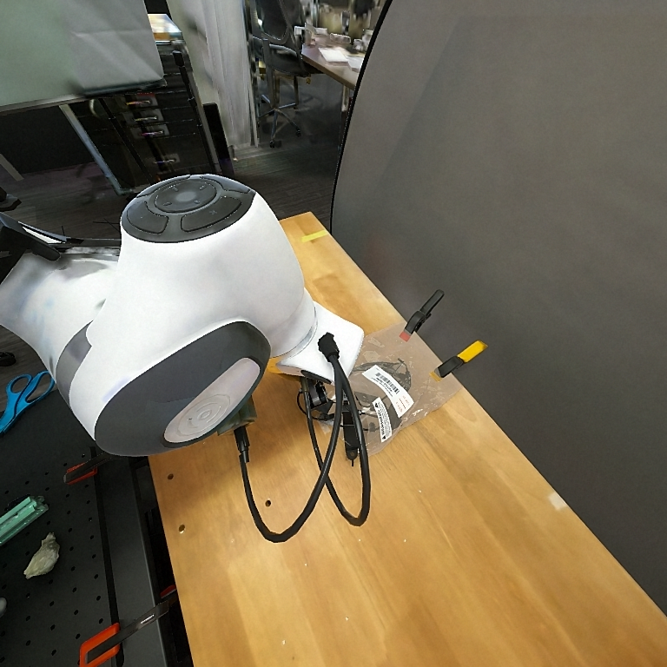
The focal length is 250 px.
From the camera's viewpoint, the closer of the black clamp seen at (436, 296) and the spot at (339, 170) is the black clamp seen at (436, 296).
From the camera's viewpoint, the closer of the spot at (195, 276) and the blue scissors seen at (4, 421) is the spot at (195, 276).
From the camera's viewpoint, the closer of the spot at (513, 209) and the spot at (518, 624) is the spot at (518, 624).
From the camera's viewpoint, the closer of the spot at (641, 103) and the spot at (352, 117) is the spot at (641, 103).
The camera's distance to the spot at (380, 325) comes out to 0.629 m.
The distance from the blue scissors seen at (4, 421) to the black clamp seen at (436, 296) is 0.905 m.
